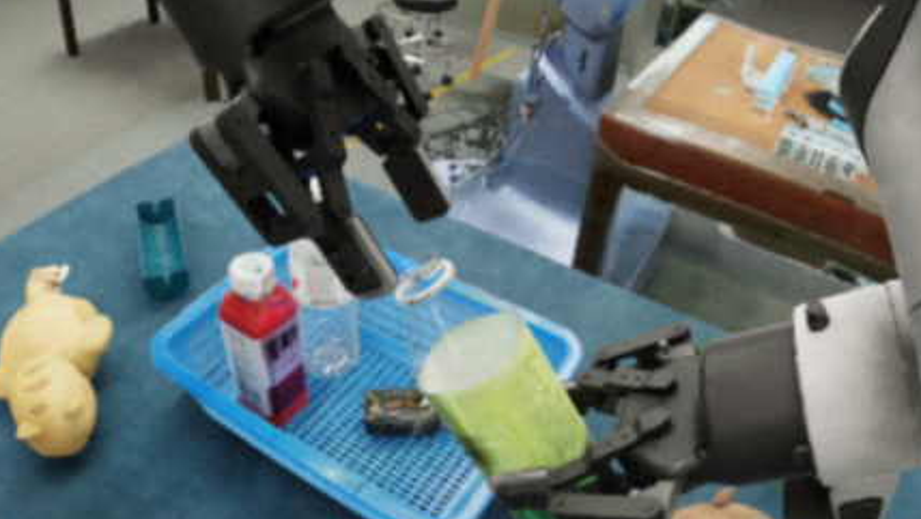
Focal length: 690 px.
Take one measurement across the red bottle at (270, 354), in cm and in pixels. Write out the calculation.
Physical span ≈ 7.1 cm
Endpoints: (228, 360), (303, 351)
Span in pixels = √((303 - 228)² + (360 - 351)²) = 76 px
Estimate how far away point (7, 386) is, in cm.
60.9
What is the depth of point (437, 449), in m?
0.655
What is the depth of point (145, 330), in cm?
76.3
